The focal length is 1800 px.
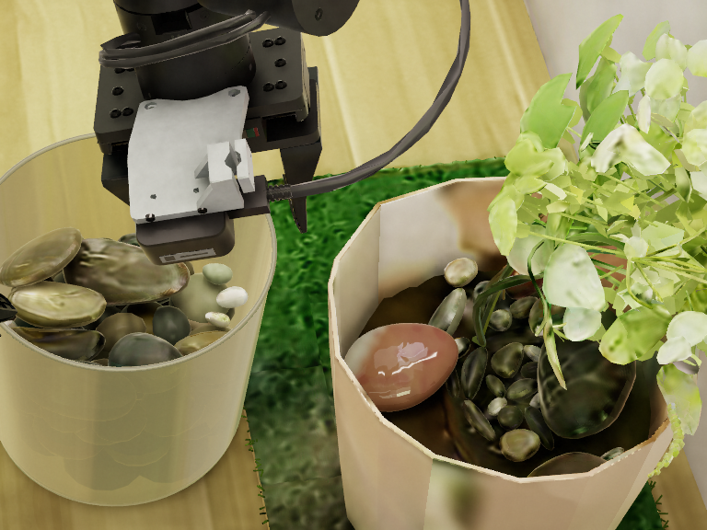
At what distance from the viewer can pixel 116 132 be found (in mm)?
852

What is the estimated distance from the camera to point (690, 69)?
2.877 feet

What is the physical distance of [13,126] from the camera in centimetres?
124.1

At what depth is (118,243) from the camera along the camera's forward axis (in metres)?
1.061

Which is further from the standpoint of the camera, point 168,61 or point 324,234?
point 324,234

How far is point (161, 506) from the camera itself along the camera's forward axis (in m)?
1.069

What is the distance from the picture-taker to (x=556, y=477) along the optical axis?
89.0 centimetres

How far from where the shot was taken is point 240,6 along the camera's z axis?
776 mm

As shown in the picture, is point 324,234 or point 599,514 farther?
point 324,234

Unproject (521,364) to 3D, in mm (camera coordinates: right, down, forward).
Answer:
(96, 57, 1021)

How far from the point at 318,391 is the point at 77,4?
38.1 centimetres

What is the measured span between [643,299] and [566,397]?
0.387 feet

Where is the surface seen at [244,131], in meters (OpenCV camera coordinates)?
(-0.052, -0.064, 0.852)

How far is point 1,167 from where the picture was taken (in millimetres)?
1218

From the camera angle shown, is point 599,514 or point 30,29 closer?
point 599,514

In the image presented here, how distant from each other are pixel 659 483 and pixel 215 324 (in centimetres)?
29.3

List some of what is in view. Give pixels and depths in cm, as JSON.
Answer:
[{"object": "long dark stone", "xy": [477, 358], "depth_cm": 101.2}, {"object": "flat pebble", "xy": [44, 294], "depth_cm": 101.9}, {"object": "smooth pebble", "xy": [400, 364], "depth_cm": 99.5}]

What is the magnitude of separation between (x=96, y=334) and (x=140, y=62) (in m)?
0.263
